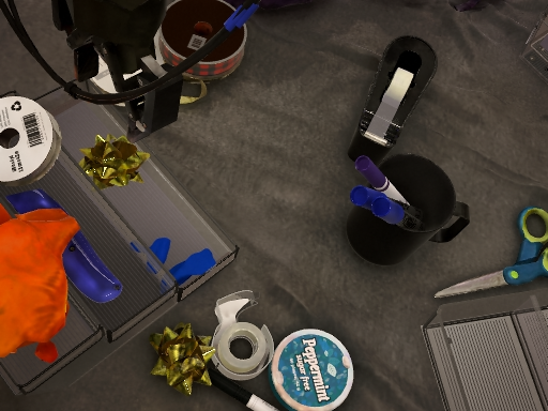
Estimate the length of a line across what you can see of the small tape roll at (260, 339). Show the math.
True size ≈ 8.1 cm
Opposite edges: (227, 295), (250, 378)
Apparent size = √((250 − 227)² + (378 − 295)²) = 86 px
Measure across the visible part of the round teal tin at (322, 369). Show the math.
True size ≈ 7.9 cm
Opposite edges: (268, 369), (352, 369)
Apparent size = 352 − 268 = 84 px
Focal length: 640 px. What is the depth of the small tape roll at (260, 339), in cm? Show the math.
Depth = focal length × true size / apparent size = 640 × 8.1 / 86 = 60.3 cm
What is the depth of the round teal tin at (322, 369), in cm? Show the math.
Depth = focal length × true size / apparent size = 640 × 7.9 / 84 = 60.2 cm
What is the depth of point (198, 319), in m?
0.612
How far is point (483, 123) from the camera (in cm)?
77.1
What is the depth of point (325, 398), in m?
0.579
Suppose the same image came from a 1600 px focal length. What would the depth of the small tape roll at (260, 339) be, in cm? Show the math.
Depth = focal length × true size / apparent size = 1600 × 8.1 / 86 = 150.7 cm
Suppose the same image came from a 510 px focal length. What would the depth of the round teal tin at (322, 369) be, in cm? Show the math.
Depth = focal length × true size / apparent size = 510 × 7.9 / 84 = 48.0 cm
